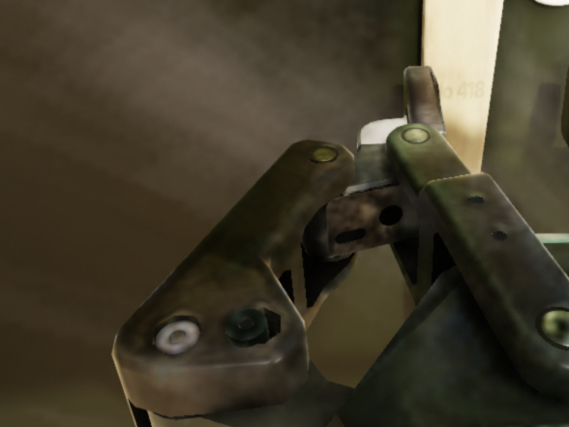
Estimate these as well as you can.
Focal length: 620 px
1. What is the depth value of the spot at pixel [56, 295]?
The depth is 0.233 meters.
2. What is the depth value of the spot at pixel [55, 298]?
The depth is 0.233 meters.
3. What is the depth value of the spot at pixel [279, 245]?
The depth is 0.100 meters.
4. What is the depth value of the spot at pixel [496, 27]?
The depth is 0.156 meters.
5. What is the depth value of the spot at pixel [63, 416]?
The depth is 0.268 meters.
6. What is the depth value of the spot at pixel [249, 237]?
The depth is 0.100 meters.
